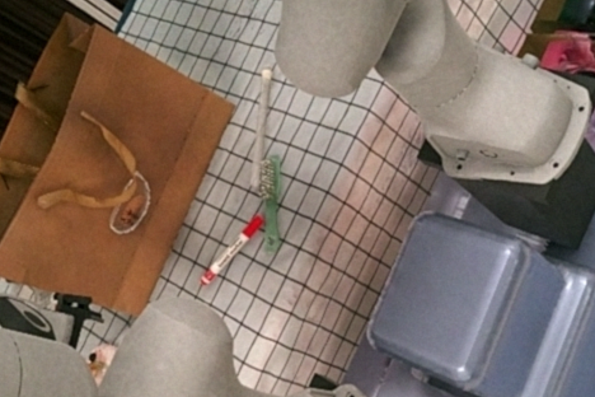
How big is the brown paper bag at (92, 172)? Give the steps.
Real span ≈ 39.2 cm
Edge pixels: (40, 288), (146, 52)
Span in the image = sqrt((146 - 40)^2 + (288 - 52)^2) = 259 px
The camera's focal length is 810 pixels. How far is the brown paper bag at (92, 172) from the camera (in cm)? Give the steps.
Distance from the camera = focal length * real span / span in the image = 810 * 39.2 / 259 = 122.6 cm
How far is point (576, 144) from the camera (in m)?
1.015
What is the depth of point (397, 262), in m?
1.108
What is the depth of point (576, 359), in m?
1.128
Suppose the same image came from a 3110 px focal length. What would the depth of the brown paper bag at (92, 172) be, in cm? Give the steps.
Distance from the camera = focal length * real span / span in the image = 3110 * 39.2 / 259 = 470.7 cm
